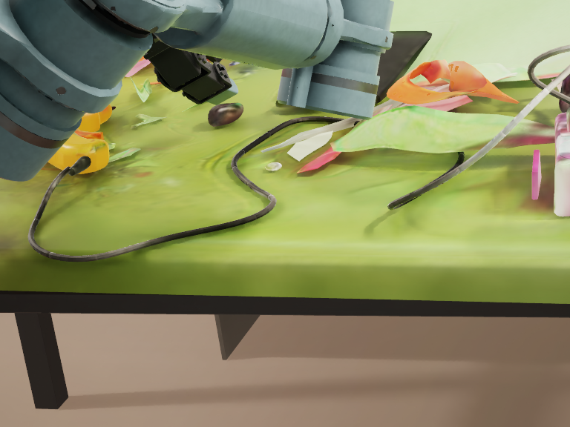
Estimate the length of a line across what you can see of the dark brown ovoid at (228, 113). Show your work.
Actual size ≈ 2.9 cm
Edge pixels: (207, 116), (243, 111)
Apparent size = √((243 - 207)² + (116 - 111)²) = 36 px
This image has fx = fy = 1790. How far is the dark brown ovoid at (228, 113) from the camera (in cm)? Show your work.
Distance from the camera = focal length · actual size / apparent size = 1790 · 2.9 / 36 = 144.2 cm
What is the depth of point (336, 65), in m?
1.126
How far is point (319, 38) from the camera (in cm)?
107.2
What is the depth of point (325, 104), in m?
1.125
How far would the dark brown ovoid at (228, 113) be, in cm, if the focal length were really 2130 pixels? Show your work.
Distance from the camera = focal length · actual size / apparent size = 2130 · 2.9 / 36 = 171.6 cm
